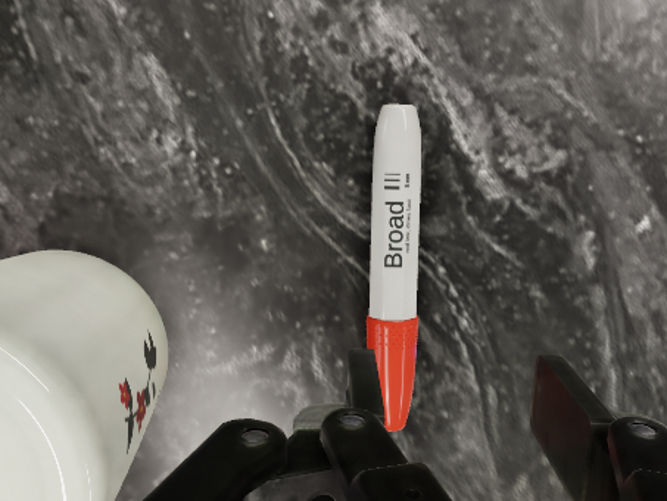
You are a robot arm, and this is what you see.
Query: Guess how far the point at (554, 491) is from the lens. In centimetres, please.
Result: 29.1 cm.
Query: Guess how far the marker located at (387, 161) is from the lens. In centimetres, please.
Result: 24.4 cm.
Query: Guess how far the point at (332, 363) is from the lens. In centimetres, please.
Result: 27.5 cm.
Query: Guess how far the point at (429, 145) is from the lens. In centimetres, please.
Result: 25.7 cm.
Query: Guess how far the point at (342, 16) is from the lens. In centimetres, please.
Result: 24.6 cm.
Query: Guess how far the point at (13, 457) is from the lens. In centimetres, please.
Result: 16.7 cm.
